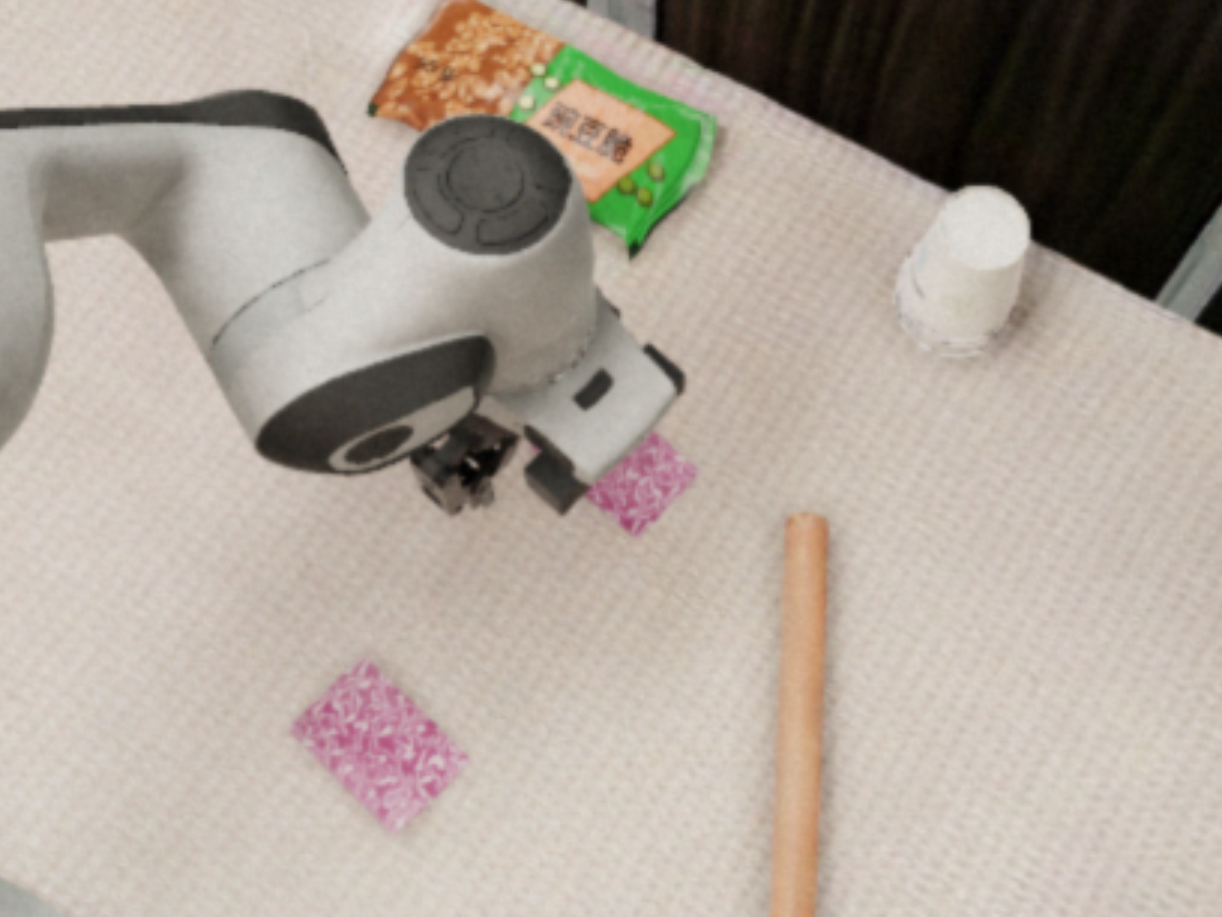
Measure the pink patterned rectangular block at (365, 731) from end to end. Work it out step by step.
Physical size ≈ 8.5 cm
Opposite edges: (326, 692), (434, 799)
Size in pixels = √((434 - 326)² + (799 - 692)²) = 152 px
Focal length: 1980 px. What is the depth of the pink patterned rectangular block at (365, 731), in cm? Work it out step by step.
Depth = focal length · physical size / size in pixels = 1980 · 8.5 / 152 = 110.7 cm
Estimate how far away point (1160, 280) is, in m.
1.729
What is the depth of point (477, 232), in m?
0.817
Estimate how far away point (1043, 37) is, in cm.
137.6
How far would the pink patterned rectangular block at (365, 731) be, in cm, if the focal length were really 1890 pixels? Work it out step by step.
Depth = focal length · physical size / size in pixels = 1890 · 8.5 / 152 = 105.7 cm
